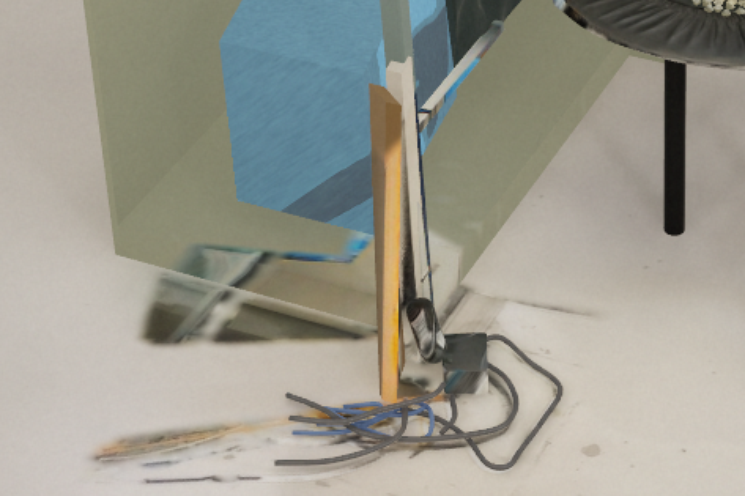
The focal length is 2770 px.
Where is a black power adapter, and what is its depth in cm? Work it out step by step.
Position in the image: (463, 366)
Edge pixels: (417, 345), (486, 345)
Size in the image = 486 - 417 = 69 px
Real size ≈ 8.6 cm
Distance = focal length × real size / size in the image = 2770 × 8.6 / 69 = 345.2 cm
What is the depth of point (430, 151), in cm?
372.8
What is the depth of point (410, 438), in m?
3.290
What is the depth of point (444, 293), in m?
3.522
